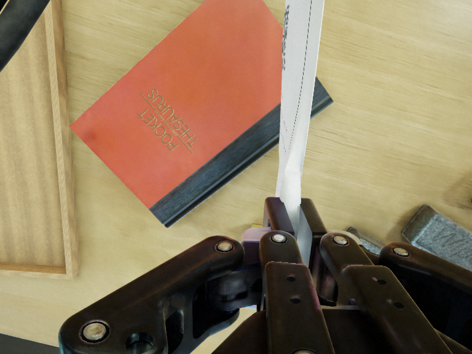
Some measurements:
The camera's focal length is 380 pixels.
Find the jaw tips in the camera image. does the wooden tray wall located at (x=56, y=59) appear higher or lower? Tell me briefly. The wooden tray wall located at (x=56, y=59) is higher in the camera image.
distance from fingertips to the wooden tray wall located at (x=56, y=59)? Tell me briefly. 0.349 m away.
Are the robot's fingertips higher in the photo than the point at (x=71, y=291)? Yes.
